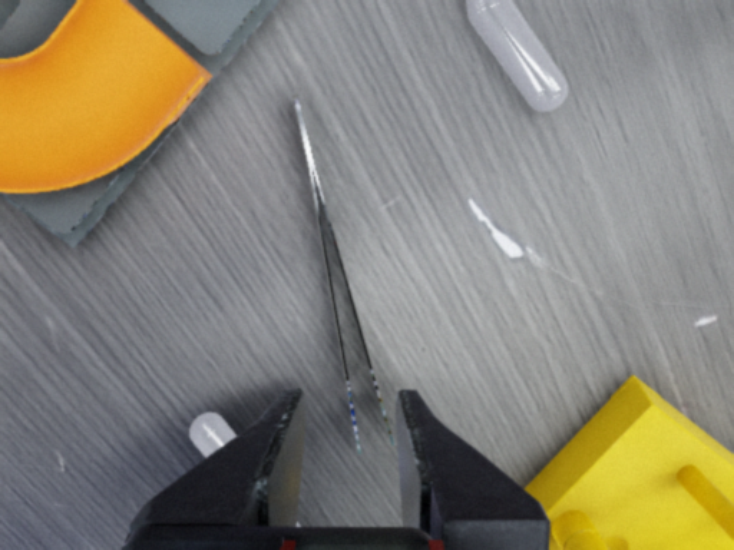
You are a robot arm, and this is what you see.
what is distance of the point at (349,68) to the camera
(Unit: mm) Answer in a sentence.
Measured from the camera, the point at (349,68) is 184 mm away.
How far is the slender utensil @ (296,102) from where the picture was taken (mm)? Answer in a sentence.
The camera is separated from the slender utensil @ (296,102) by 177 mm.
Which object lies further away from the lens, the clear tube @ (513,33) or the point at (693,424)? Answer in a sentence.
Out of the clear tube @ (513,33) and the point at (693,424), the one further from the camera is the point at (693,424).
